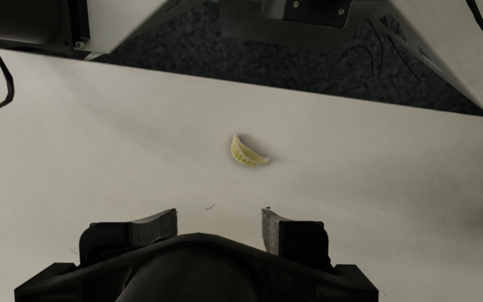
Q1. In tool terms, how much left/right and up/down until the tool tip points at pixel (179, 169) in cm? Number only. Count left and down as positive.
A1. +6.8, -2.3

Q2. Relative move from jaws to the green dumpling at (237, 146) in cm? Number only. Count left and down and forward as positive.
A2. -1.4, -5.7, +8.5

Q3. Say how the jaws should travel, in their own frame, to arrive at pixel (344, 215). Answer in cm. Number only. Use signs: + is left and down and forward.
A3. -16.9, +4.7, +13.4

